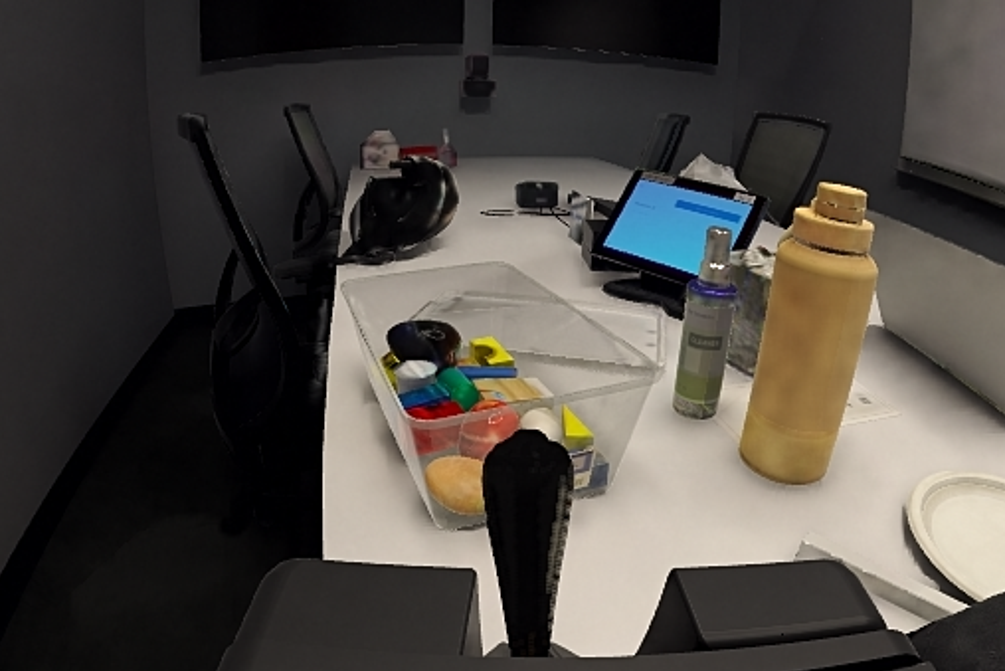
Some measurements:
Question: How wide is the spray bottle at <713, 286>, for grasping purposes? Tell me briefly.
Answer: Roughly 4.9 cm.

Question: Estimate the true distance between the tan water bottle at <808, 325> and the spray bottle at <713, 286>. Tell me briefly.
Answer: About 12.6 cm apart.

